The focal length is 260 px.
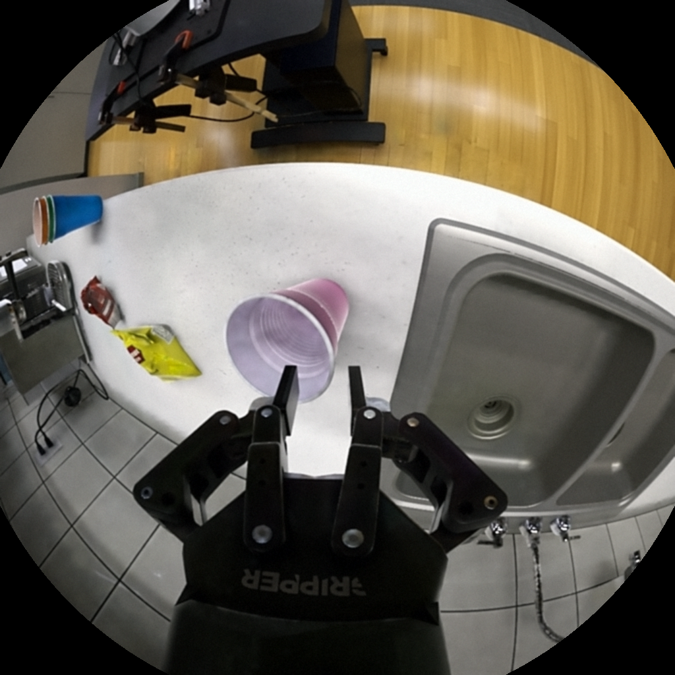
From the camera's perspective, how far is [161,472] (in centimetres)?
7.2

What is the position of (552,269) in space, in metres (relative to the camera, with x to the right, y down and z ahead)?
(0.218, -0.069, 0.193)

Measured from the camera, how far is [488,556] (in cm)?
36.9

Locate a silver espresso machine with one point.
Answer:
(45, 337)

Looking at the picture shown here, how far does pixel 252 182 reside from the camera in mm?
244

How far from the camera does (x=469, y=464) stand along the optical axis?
79mm

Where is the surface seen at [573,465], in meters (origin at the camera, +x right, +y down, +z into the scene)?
(0.449, 0.244, 0.304)

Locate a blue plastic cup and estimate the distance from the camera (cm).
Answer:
[71, 221], 25.5 cm

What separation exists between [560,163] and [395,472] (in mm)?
1310

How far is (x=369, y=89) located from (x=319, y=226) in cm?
92.7

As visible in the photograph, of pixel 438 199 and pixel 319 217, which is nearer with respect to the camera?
pixel 438 199

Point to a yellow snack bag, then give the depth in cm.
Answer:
(171, 366), 37.5 cm

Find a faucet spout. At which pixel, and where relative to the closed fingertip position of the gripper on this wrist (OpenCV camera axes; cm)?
(536, 553), offset (42.2, 42.5, 13.6)

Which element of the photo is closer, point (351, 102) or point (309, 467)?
point (309, 467)

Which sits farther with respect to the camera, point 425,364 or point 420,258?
point 425,364

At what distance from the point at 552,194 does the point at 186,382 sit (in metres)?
1.406

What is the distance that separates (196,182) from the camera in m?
0.258

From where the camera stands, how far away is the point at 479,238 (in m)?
0.207

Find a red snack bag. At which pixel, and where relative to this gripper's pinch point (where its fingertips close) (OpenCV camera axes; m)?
[100, 297], offset (-0.469, -0.105, 0.212)

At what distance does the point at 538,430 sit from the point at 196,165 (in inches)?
70.43

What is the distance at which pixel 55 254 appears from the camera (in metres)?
0.455

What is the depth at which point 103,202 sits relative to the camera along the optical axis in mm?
312

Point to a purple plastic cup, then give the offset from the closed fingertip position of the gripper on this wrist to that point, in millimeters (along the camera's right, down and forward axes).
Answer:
[310, 315], offset (-8, -38, 8)
